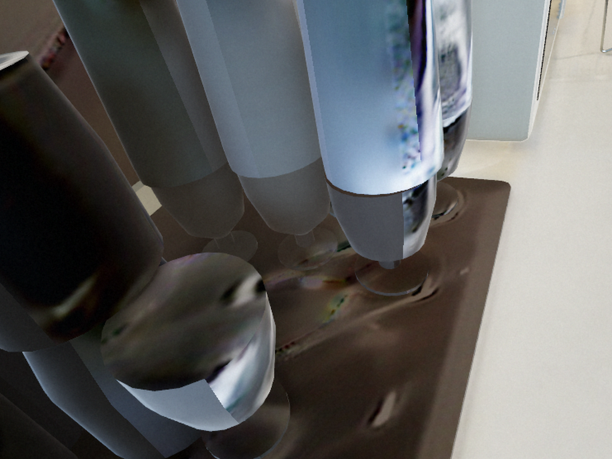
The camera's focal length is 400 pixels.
Input: What's the distance from my viewpoint to the drinking glass located at (405,225)? Tell me briefly.
Output: 8.7 inches from the camera.
Input: Quick one: point (382,73) or point (329,171), which is farther out from the camera? Answer in a sentence.
Output: Point (329,171) is further.
Input: Who's farther from the camera here, point (239,259) or point (26,201)? Tell me briefly.
Output: Farther: point (239,259)
Input: How far off is point (381,453) from whoever took this picture? Tell me briefly.
Output: Somewhere near 7.4 inches.
Input: How far from the drinking glass located at (405,225) is point (26,201)? Answer in a sentence.
Output: It comes to 6.7 inches.
Input: Is point (37,423) out past 20 inches from the camera? (yes/no)
Output: No
